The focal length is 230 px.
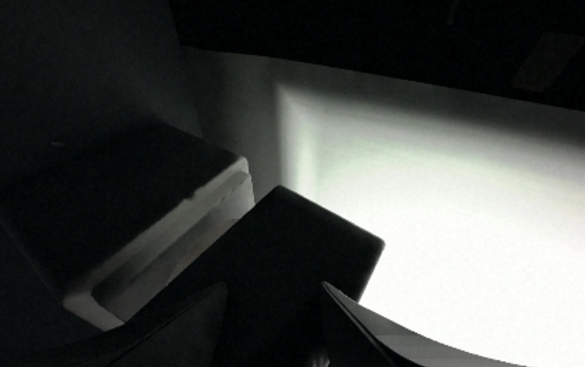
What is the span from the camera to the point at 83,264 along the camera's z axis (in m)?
0.122

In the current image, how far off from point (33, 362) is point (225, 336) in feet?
0.253

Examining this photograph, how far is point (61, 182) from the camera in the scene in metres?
0.166

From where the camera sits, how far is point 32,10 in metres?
0.135

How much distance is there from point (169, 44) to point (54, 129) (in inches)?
4.81

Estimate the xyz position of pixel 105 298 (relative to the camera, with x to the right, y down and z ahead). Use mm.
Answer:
(-99, 60, 120)

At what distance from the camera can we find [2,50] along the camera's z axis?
13.2 cm

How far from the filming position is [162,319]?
0.061 m

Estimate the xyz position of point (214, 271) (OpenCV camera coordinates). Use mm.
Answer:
(-42, 46, 122)

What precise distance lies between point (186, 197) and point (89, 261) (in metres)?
0.061

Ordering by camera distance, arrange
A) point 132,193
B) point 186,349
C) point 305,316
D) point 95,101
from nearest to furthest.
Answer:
1. point 186,349
2. point 305,316
3. point 132,193
4. point 95,101

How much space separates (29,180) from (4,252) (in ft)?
0.195

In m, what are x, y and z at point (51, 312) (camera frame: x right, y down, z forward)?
(-0.234, 0.124, 0.220)

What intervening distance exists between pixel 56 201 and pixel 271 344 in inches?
6.71

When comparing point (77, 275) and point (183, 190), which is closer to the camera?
point (77, 275)

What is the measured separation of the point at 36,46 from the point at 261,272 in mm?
208

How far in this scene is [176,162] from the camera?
185 millimetres

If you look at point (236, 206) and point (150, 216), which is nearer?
point (150, 216)

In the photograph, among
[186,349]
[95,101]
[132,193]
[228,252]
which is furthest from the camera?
[95,101]

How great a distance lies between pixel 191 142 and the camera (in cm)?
20.7

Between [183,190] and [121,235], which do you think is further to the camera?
[183,190]

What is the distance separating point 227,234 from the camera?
13.8 cm

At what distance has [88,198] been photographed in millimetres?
155
